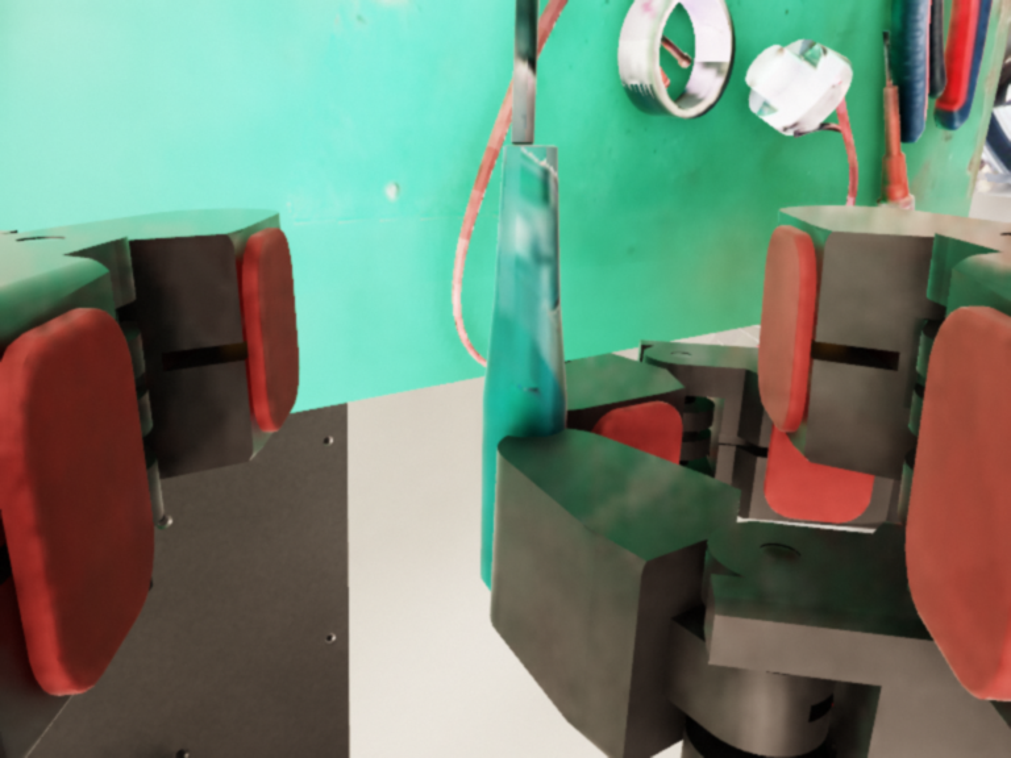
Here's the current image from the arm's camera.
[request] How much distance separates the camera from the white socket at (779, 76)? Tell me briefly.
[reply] 0.366 metres, roughly.
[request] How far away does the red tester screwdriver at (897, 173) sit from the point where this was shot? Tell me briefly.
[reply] Approximately 0.478 metres.
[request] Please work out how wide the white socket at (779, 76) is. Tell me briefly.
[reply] 0.042 metres
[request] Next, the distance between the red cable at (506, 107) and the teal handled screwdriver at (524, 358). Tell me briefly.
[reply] About 0.140 metres.
